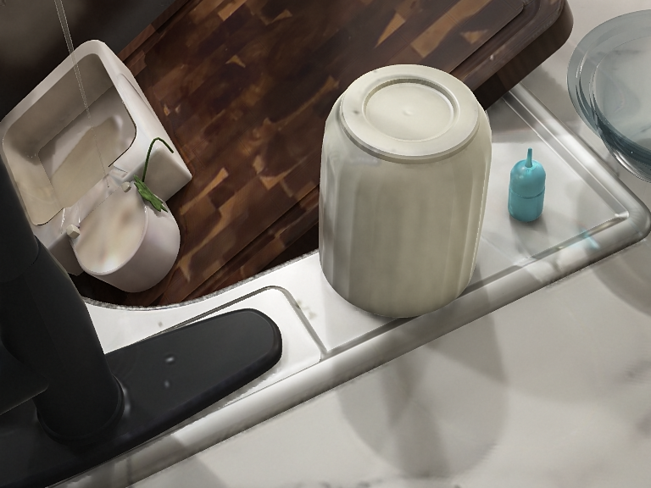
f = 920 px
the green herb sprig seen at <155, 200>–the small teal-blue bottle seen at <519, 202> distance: 298 millimetres
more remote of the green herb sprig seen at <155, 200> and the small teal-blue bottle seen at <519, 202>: the green herb sprig
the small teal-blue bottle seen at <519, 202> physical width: 25 millimetres
